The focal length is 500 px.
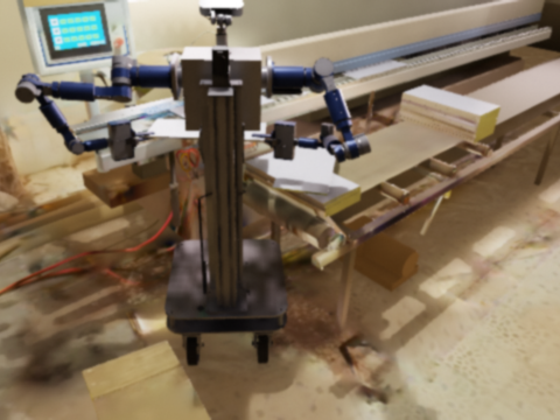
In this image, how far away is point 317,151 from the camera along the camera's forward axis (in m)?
2.452

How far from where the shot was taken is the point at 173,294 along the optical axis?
213.3 centimetres

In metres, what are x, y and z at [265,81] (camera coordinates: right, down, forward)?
(-0.054, -0.473, 1.828)

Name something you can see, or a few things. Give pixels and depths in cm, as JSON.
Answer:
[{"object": "white panel", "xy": [166, 132], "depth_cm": 210.5}, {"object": "support rail", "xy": [386, 81], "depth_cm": 318.0}, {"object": "control panel", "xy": [118, 11], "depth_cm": 223.1}]

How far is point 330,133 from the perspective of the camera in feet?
6.587

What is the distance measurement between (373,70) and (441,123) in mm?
557

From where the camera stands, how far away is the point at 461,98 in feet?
9.709

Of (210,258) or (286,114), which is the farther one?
(286,114)

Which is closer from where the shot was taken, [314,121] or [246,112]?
[246,112]

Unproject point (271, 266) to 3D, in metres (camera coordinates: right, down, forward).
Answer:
(-0.041, 0.264, 2.323)

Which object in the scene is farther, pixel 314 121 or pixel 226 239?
pixel 314 121

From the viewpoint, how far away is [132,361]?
1.929 m

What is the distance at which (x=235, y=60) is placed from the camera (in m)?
1.730

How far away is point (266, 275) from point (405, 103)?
147.1 cm

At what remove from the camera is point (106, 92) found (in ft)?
5.828

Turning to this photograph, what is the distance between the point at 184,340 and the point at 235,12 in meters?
1.368

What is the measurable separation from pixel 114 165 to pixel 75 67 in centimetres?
49.4

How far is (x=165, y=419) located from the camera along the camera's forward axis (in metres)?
1.718
